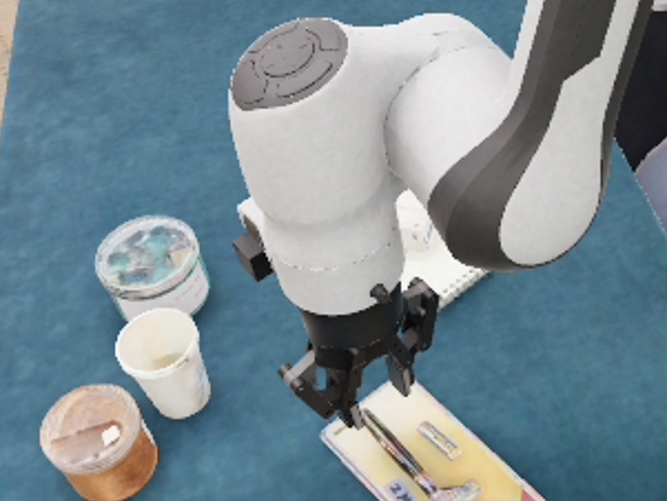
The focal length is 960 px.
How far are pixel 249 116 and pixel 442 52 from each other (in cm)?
12.1

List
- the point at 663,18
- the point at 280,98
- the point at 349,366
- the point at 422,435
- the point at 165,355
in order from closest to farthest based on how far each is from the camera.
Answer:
the point at 280,98
the point at 349,366
the point at 422,435
the point at 165,355
the point at 663,18

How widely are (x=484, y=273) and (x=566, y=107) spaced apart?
0.455 metres

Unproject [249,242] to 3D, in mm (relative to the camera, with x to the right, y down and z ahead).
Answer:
(-61, -5, 693)

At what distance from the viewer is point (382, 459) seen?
2.664 feet

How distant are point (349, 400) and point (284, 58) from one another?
0.295m

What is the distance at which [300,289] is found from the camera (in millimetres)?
622

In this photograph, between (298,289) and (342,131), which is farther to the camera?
(298,289)

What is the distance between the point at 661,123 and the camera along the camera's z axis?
4.379ft

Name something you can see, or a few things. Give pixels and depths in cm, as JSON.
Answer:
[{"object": "brown round jar", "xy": [111, 484], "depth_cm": 81.2}, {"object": "white paper cup", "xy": [158, 360], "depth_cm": 89.9}, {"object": "yellow razor package", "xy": [417, 468], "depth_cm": 78.6}]

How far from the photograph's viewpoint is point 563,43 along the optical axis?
46.8 centimetres

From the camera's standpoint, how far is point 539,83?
1.564 feet

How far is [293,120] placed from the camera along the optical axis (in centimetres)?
52.0

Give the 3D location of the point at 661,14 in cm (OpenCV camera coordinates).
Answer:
(40.6, -29.2, 120.9)

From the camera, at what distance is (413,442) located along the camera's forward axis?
81.9 cm

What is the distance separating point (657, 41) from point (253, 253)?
771 millimetres

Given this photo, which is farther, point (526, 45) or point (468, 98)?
point (468, 98)

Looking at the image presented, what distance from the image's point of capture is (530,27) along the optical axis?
47.6cm
